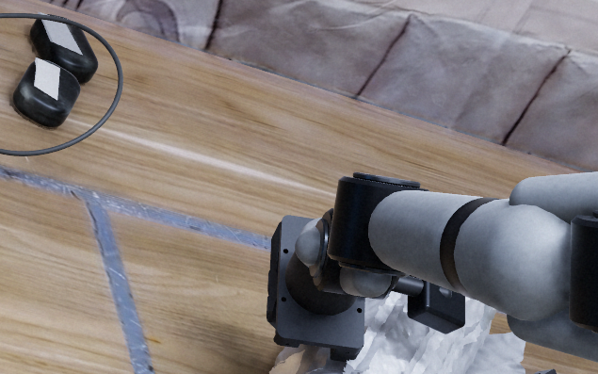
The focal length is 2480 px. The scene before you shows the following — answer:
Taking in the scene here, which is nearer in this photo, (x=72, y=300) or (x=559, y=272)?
(x=559, y=272)

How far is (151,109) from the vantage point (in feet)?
7.014

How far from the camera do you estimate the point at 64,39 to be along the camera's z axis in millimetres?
2104

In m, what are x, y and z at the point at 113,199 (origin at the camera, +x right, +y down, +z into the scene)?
(-0.149, 0.010, 1.996)

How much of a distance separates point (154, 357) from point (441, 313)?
219mm

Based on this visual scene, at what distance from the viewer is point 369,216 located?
5.376 ft

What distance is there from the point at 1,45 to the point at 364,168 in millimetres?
371

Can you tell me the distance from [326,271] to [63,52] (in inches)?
18.81

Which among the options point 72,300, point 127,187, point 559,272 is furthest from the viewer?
point 127,187

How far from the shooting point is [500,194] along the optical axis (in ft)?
7.761

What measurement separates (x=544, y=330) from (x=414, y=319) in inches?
14.68

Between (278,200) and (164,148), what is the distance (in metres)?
0.111

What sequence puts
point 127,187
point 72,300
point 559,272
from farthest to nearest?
point 127,187 > point 72,300 > point 559,272

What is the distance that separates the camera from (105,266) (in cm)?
191.7

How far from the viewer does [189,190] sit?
81.45 inches

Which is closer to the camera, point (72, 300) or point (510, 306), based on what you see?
point (510, 306)

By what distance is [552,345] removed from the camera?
145.8cm

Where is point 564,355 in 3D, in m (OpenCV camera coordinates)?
(0.235, 0.149, 2.191)

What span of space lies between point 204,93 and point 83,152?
212 mm

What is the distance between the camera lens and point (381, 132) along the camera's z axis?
2.334m

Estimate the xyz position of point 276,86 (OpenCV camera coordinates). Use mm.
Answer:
(-21, -93, 2293)

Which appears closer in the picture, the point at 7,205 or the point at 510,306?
the point at 510,306

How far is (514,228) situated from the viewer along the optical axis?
4.734ft
